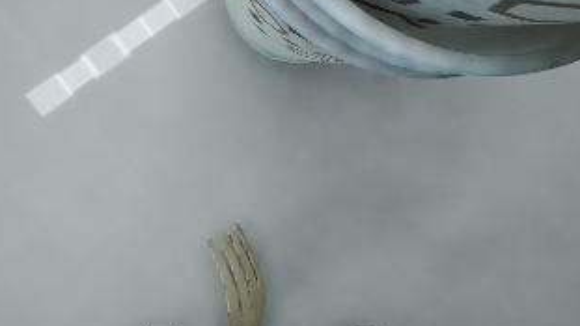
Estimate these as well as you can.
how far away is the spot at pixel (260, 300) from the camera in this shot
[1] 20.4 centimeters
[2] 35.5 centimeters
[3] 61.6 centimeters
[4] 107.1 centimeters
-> [1]
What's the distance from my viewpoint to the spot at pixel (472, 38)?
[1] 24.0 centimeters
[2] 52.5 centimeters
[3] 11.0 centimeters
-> [3]
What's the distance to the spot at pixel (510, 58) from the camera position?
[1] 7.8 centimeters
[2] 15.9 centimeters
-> [1]
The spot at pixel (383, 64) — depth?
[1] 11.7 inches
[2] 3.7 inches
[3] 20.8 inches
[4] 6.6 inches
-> [2]
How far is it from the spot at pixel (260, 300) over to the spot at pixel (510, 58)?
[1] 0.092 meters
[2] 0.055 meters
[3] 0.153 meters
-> [3]
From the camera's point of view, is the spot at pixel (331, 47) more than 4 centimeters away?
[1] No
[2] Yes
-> [2]
